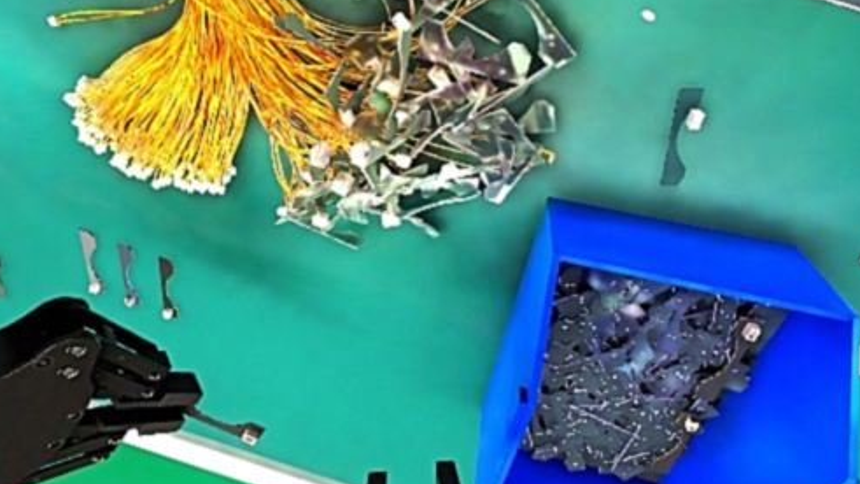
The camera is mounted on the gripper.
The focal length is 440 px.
### I need the approach-axis distance from the fingertips to the blue bin @ column 594, row 439. A rough figure will do.
3 inches in the pointing direction.

### Per the end effector's camera, does it need to go up or down to point at the flat dark gray strip @ column 673, row 163?
In the picture, up.

### Estimate the left/right move needed to align the gripper with the blue bin @ column 594, row 439. A rough figure will do.
I'd say 5 inches right.

### From fingertips to the flat gray-brown strip @ column 239, row 430, what's the distance? A rough figure will do.
4 inches in a straight line.

### How far off is the spot at column 596, row 256 from the hand's fingertips? A rough figure will do.
About 5 inches from the spot at column 596, row 256.

### Tell me the gap between the fingertips and the spot at column 608, row 313. A rough figure will do.
That's about 5 inches.

### Is the flat dark gray strip @ column 673, row 163 beyond where the jaws end up after a 0.6 inches advance along their pointing direction? (yes/no)
yes

### Operator question: is the flat dark gray strip @ column 673, row 163 to the gripper's left in this view? (yes/no)
no

